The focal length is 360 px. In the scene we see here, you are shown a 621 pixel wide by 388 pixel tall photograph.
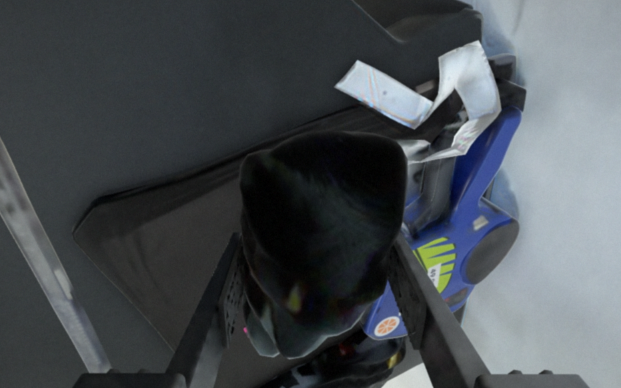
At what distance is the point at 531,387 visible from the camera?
0.090m

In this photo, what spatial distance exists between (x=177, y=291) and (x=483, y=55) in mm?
256

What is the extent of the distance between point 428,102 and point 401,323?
20.6 cm

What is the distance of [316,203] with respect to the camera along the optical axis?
0.130 metres

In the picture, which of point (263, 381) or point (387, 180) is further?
point (263, 381)

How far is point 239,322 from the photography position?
1.007ft

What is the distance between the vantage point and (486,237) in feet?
1.009

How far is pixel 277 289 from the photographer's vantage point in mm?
146

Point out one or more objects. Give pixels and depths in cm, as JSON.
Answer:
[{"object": "white label strip", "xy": [460, 73], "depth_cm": 23.0}]

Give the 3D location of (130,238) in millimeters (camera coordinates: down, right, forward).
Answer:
(27, -111, 221)

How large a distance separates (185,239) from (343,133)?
0.141m

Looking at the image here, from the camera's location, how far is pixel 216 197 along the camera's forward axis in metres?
0.230

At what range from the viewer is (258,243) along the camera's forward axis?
142 millimetres

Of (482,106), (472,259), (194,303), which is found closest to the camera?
(482,106)

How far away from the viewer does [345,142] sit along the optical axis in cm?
14.6

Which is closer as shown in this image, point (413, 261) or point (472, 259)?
point (413, 261)

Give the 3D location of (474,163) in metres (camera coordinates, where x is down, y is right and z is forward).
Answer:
(-0.022, 0.118, 0.263)

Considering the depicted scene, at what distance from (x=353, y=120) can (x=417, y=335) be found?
0.481 feet
